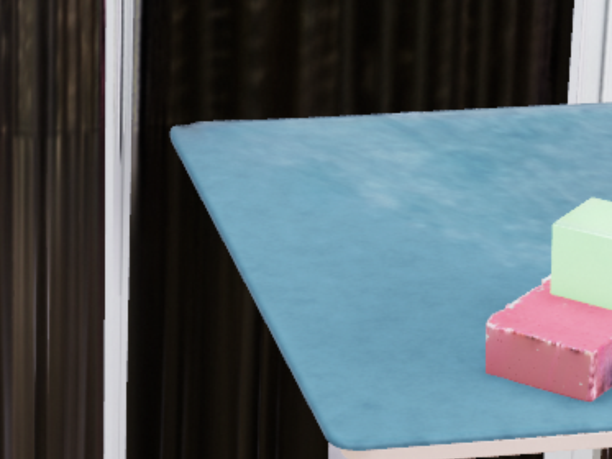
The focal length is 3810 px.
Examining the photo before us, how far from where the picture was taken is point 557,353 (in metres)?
3.28

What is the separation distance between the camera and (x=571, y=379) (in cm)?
328.3

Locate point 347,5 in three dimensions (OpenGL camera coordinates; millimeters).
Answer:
(44, 242, -4117)

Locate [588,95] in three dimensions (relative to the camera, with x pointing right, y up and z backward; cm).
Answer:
(29.9, 14.2, -403.7)

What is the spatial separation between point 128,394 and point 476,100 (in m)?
0.58

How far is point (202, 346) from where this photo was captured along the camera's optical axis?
4333 mm

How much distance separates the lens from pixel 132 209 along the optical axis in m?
4.30

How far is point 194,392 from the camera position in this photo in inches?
171.51

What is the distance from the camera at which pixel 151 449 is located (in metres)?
4.41

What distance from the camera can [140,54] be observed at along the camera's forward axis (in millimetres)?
4222

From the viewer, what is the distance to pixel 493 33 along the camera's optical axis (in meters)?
4.07
